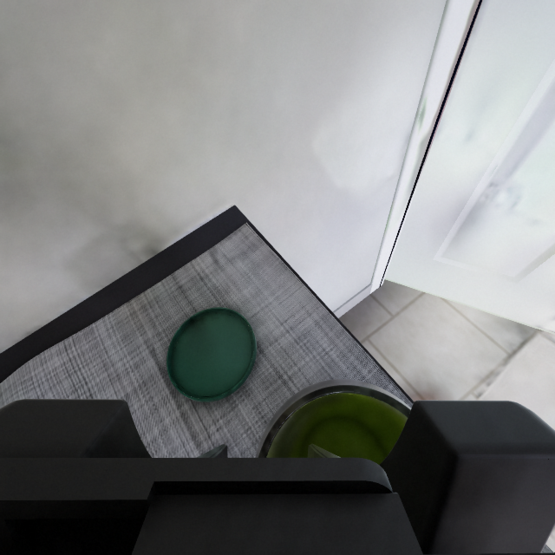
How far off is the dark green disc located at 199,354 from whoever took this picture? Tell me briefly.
The distance between the lens and the dark green disc located at 199,354 is 27 cm.

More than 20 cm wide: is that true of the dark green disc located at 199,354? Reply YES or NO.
NO

